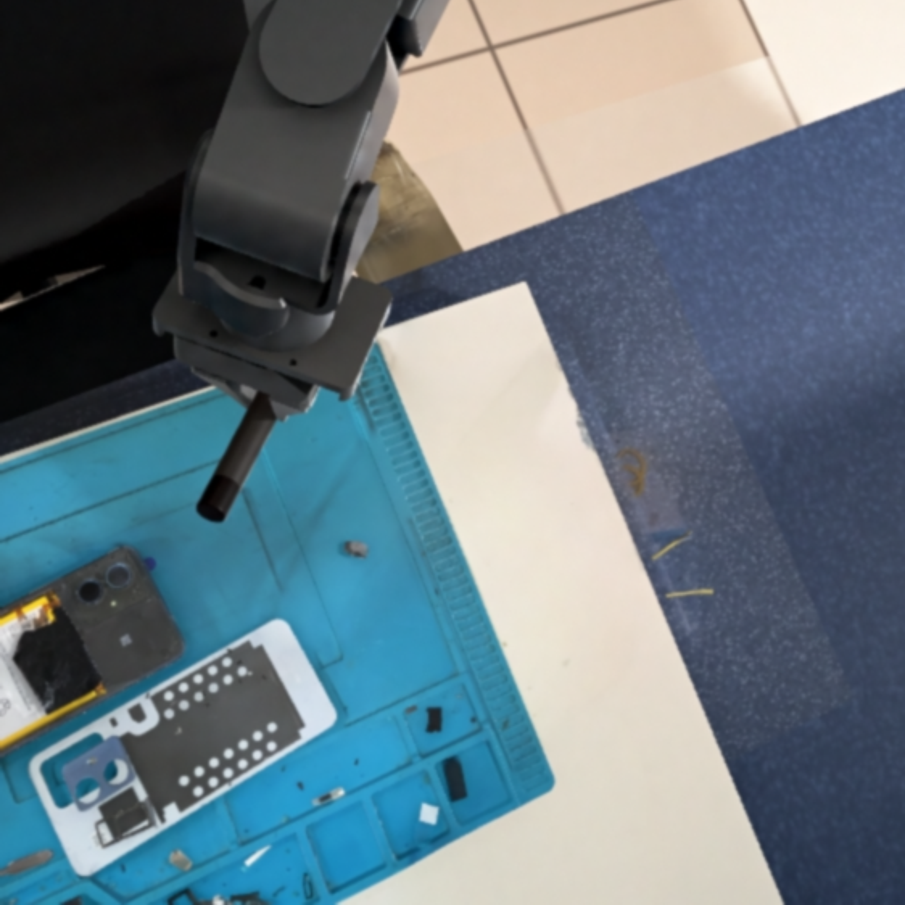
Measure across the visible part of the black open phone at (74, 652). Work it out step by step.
Actual size ~ 7.4 cm
Opposite edges: (41, 587), (100, 703)
Apparent size = sqrt((100 - 41)**2 + (703 - 587)**2) = 130 px
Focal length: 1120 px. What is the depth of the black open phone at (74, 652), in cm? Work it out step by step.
Depth = focal length * actual size / apparent size = 1120 * 7.4 / 130 = 63.8 cm
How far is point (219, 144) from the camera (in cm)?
45.4
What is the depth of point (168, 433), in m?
0.684
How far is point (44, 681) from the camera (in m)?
0.624
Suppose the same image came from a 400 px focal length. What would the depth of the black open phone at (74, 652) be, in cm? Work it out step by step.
Depth = focal length * actual size / apparent size = 400 * 7.4 / 130 = 22.8 cm
